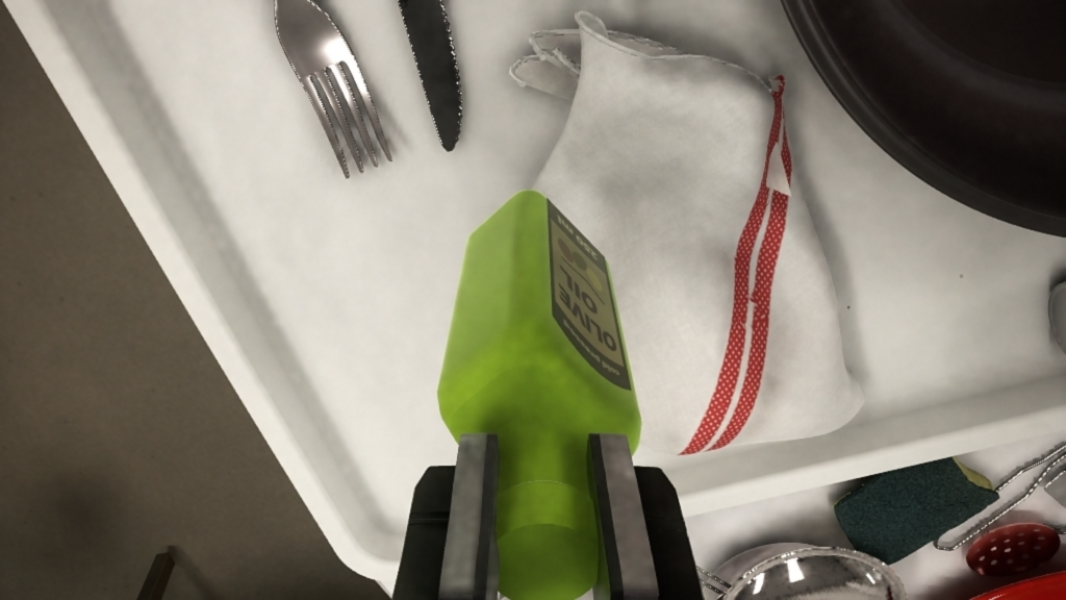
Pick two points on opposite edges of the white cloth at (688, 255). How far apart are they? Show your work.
Real size ~ 15.8 cm
Opposite edges: (633, 35), (736, 445)
Size in the image = sqrt((736 - 633)**2 + (445 - 35)**2) = 423 px
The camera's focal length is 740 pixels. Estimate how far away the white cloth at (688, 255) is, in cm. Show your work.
Depth = focal length * real size / size in the image = 740 * 15.8 / 423 = 27.6 cm
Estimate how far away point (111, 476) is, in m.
1.321
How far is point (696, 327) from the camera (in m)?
0.267
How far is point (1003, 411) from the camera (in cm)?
33.0
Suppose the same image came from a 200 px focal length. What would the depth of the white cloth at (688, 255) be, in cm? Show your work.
Depth = focal length * real size / size in the image = 200 * 15.8 / 423 = 7.5 cm
